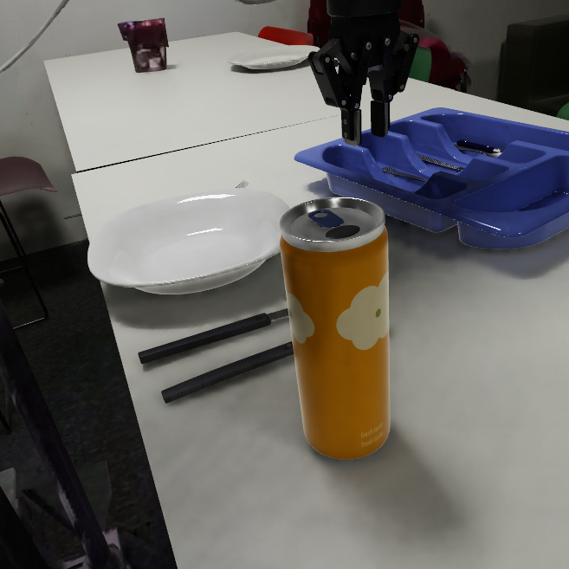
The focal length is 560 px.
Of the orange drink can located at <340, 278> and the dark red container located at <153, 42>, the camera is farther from the dark red container.
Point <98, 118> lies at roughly 123.2 centimetres from the camera.
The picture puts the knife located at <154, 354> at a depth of 45.5 centimetres.
